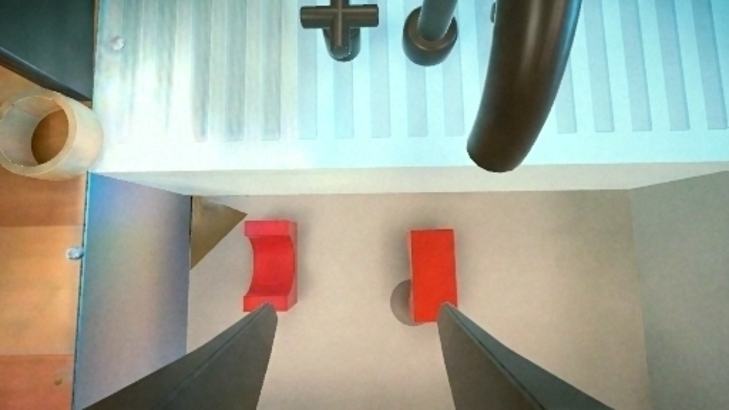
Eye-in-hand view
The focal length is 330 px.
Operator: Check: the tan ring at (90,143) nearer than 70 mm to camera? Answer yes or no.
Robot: no
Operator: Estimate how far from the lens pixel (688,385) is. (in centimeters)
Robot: 20.4
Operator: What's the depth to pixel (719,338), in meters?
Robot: 0.185
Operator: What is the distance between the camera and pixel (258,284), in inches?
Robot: 9.0
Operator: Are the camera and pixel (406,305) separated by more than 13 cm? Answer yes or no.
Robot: yes
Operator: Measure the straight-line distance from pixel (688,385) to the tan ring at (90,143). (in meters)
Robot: 0.364
